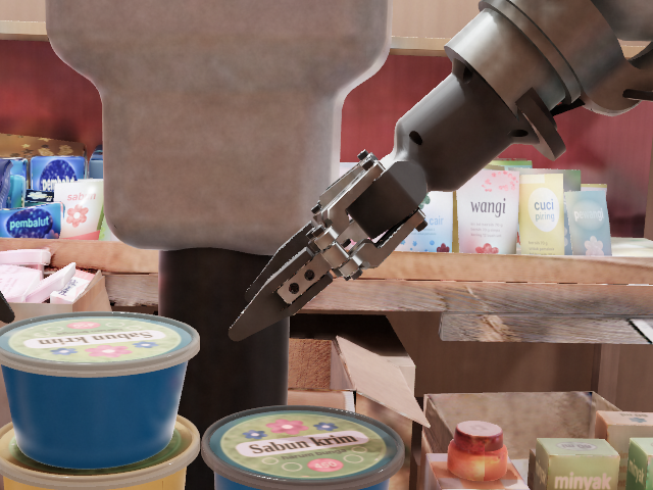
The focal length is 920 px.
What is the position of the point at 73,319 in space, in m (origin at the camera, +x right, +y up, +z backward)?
(-0.152, -0.044, -0.550)

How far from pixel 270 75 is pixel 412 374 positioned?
1070 millimetres

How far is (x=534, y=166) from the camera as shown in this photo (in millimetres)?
2196

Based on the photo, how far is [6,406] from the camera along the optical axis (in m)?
1.458

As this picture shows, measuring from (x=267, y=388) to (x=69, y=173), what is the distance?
46.55 inches

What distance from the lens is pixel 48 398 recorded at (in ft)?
1.526

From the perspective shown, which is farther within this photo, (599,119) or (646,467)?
(599,119)

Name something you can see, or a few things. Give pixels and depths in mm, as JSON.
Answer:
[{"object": "balm jar", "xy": [494, 469], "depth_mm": 512}]

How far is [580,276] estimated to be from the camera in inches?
69.91

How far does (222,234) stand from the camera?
82.2 cm

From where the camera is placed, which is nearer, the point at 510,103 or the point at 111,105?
the point at 510,103

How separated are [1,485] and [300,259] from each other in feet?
3.998

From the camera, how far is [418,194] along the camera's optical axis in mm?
454

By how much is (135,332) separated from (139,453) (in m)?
0.073

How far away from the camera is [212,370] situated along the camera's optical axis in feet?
2.808

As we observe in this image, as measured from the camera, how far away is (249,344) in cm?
85.9

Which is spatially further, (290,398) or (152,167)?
(290,398)

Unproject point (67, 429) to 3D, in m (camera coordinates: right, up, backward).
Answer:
(-0.132, -0.094, -0.469)
